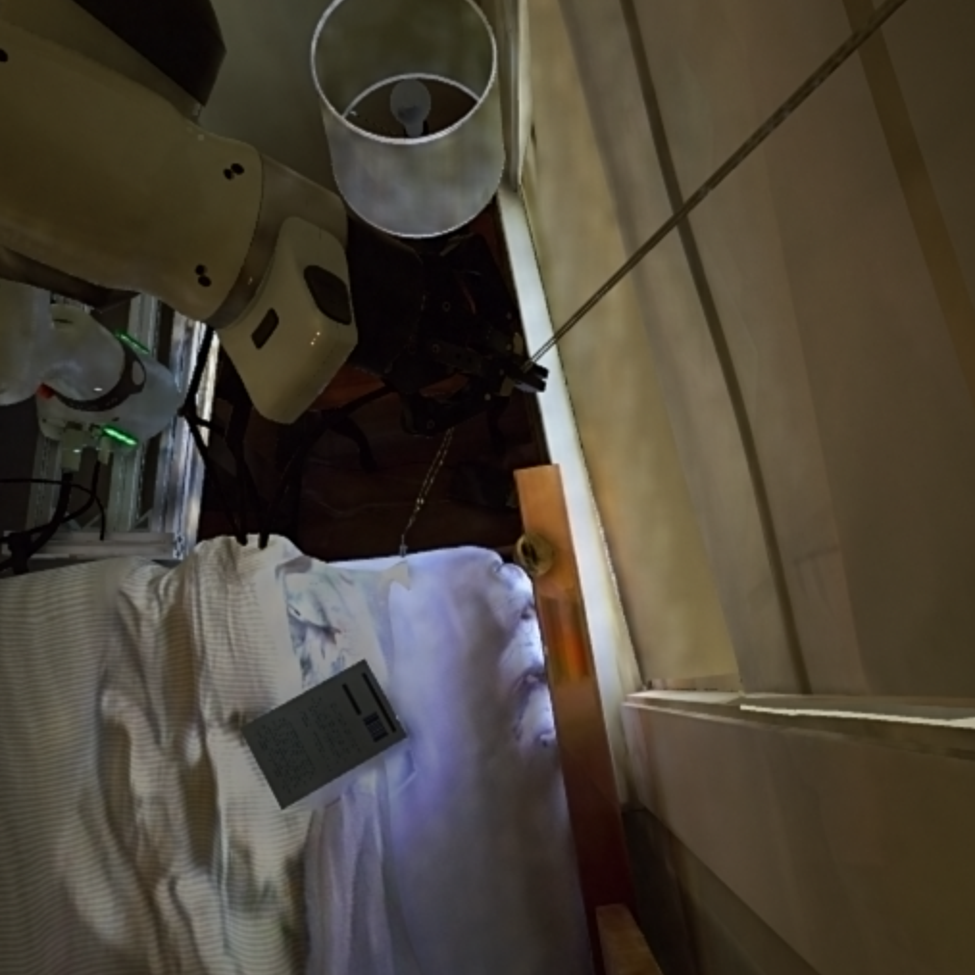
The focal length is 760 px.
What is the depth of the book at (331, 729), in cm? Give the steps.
Real size ≈ 19.5 cm
Edge pixels: (260, 769), (386, 699)
Size in the image = sqrt((386 - 260)^2 + (769 - 699)^2) = 144 px
Distance from the camera = focal length * real size / size in the image = 760 * 19.5 / 144 = 102.9 cm
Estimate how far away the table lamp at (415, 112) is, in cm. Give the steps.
Real size ≈ 25.2 cm
Edge pixels: (323, 120), (499, 105)
Size in the image = sqrt((499 - 323)^2 + (120 - 105)^2) = 177 px
Distance from the camera = focal length * real size / size in the image = 760 * 25.2 / 177 = 108.2 cm
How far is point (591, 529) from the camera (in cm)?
124.6
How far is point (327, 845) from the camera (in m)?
1.037
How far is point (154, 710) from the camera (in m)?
1.078
